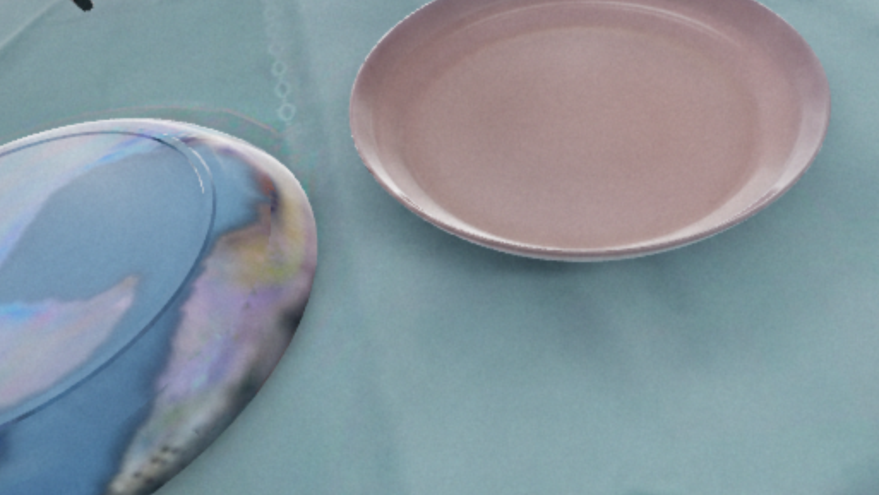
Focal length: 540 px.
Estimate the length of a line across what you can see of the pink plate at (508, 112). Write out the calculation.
Physical size ~ 24.7 cm
Opposite edges: (349, 112), (831, 112)
Size in the image = 831 - 349 = 482 px
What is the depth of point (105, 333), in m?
0.214
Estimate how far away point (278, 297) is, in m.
0.243
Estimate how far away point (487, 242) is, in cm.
22.6
